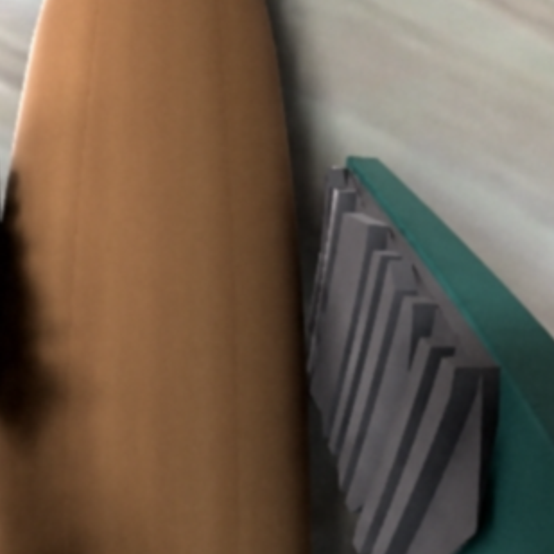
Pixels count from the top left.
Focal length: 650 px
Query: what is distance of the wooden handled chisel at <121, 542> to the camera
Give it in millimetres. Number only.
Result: 54
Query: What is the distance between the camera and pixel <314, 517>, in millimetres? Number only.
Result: 98
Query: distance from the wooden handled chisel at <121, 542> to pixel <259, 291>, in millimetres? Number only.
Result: 28
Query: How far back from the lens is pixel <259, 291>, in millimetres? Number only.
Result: 66
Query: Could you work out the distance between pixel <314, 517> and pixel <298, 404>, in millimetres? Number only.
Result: 38
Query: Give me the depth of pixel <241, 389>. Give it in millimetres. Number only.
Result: 62
